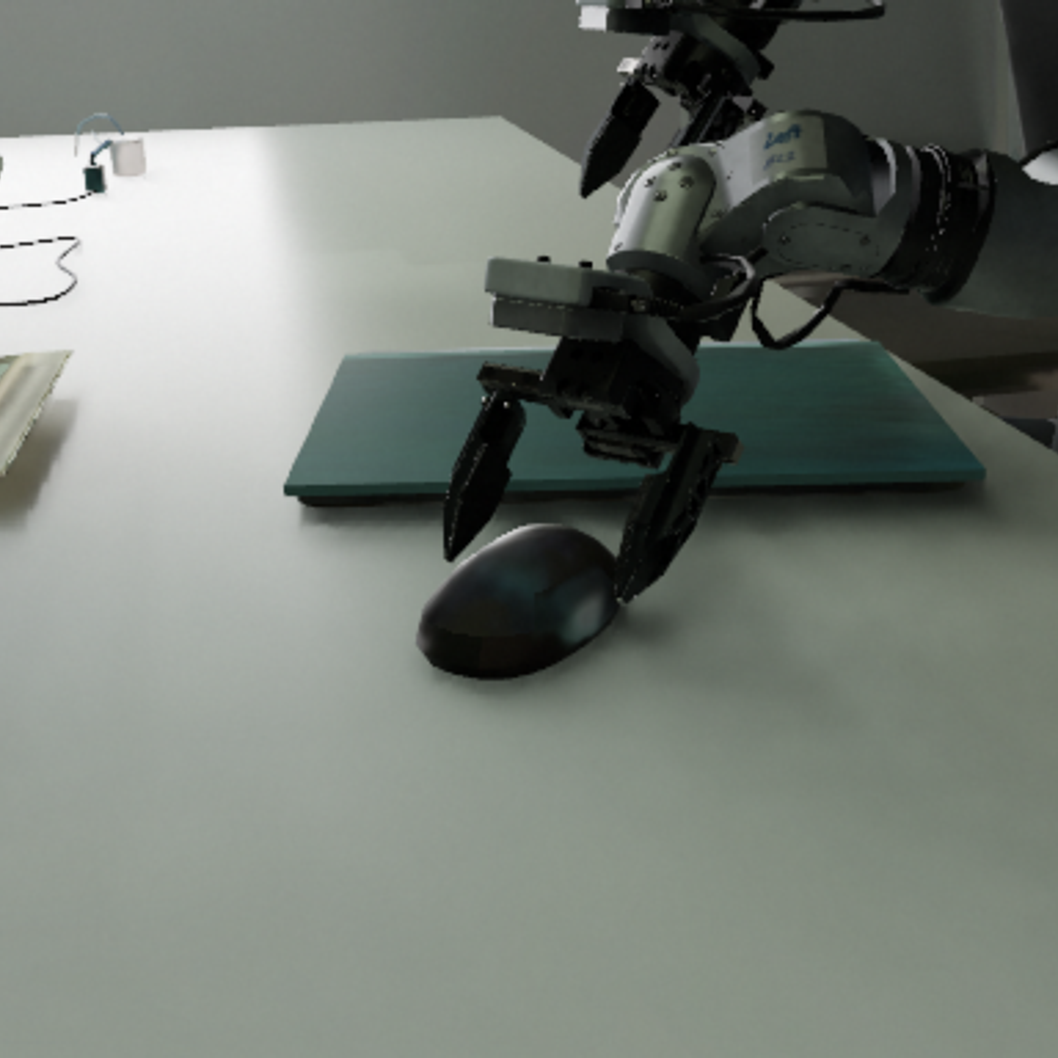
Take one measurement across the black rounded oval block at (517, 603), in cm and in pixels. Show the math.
True size ≈ 5.6 cm
Edges: (482, 550), (557, 663)
Apparent size = √((557 - 482)² + (663 - 550)²) = 136 px
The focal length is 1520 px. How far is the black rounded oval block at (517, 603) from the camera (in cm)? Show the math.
Distance from the camera = focal length × true size / apparent size = 1520 × 5.6 / 136 = 62.6 cm
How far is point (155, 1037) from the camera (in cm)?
40.0
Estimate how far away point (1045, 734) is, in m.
0.534
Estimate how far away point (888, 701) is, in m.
0.560
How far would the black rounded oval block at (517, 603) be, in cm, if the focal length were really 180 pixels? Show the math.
Distance from the camera = focal length × true size / apparent size = 180 × 5.6 / 136 = 7.4 cm
